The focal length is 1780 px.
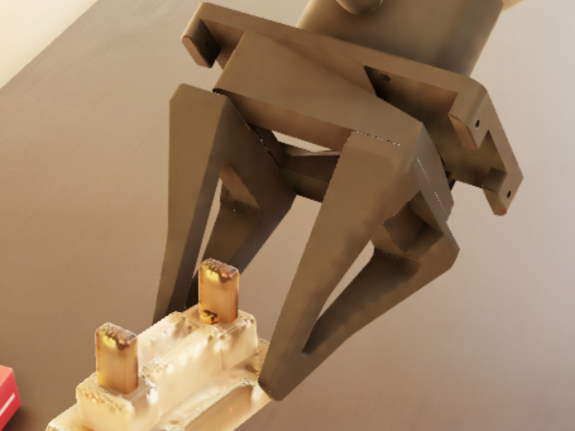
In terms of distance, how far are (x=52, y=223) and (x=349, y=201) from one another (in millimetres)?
439

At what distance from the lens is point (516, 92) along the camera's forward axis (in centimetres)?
109.9

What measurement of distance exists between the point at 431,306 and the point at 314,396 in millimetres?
100

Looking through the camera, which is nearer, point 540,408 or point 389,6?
point 389,6

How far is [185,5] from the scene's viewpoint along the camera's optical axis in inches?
47.15

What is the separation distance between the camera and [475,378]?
82.1cm

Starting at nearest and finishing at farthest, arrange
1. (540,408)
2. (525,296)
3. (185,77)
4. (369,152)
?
(369,152)
(540,408)
(525,296)
(185,77)

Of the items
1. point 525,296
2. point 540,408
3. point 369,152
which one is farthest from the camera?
point 525,296

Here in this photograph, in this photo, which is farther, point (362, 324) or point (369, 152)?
point (362, 324)

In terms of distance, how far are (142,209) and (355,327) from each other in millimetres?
416

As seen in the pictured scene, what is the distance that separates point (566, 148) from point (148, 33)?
11.40 inches

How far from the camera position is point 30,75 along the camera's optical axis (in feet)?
3.574

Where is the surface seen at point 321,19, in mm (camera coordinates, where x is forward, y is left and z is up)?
(549, -11, 60)

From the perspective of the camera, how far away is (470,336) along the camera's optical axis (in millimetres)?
852

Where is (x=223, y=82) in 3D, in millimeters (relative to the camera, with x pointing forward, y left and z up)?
(540, 20, 40)

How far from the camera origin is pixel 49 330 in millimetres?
840

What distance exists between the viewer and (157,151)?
3.306ft

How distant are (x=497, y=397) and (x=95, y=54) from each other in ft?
1.382

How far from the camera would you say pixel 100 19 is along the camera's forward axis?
3.839 feet

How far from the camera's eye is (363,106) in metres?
0.524

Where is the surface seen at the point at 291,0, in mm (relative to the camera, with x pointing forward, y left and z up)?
(1214, -3, 146)

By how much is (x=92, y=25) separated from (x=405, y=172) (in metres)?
0.679

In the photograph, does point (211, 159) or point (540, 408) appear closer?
point (211, 159)
